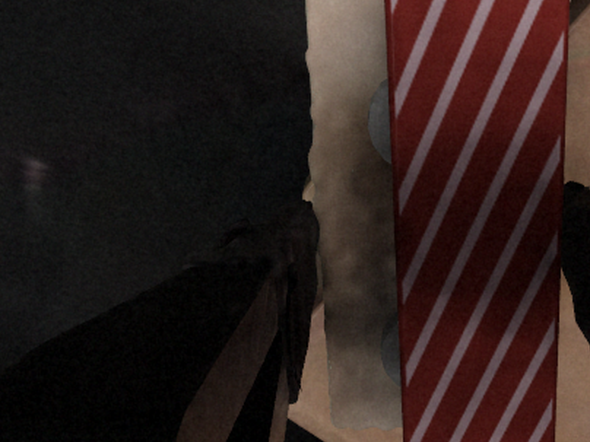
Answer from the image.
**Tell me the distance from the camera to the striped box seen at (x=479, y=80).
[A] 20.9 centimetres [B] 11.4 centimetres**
[B] 11.4 centimetres

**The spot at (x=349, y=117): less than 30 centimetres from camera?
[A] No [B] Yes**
[B] Yes

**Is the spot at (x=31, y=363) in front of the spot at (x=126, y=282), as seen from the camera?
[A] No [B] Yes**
[B] Yes

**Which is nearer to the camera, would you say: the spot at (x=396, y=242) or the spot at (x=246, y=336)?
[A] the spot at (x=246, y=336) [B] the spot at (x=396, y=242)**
[A] the spot at (x=246, y=336)

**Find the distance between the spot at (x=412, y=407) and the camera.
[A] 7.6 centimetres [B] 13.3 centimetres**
[B] 13.3 centimetres

